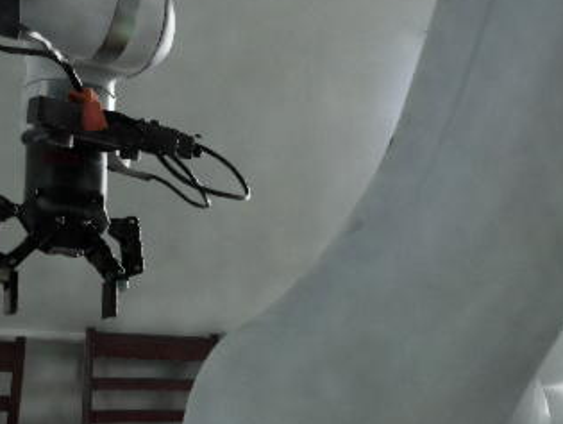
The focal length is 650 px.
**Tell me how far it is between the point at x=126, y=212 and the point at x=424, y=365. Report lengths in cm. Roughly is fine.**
193

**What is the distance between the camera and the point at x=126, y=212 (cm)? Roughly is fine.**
206

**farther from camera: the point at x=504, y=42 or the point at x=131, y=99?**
point at x=131, y=99

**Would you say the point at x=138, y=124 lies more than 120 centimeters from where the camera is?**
no

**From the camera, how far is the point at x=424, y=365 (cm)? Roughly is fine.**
21

